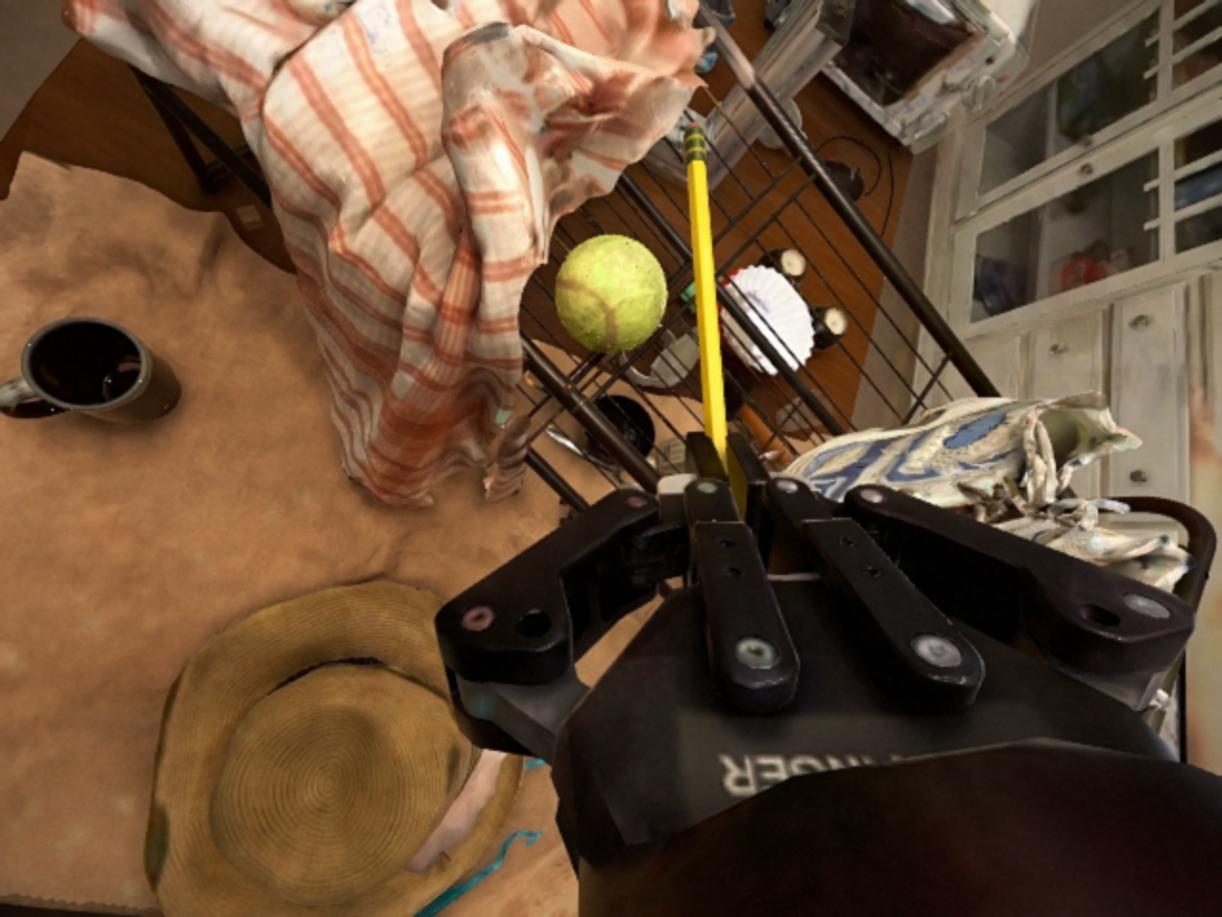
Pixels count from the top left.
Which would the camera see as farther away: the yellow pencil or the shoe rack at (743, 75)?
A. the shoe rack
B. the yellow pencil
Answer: A. the shoe rack
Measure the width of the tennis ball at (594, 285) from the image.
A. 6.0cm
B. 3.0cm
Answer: A. 6.0cm
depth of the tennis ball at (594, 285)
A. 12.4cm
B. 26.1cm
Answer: B. 26.1cm
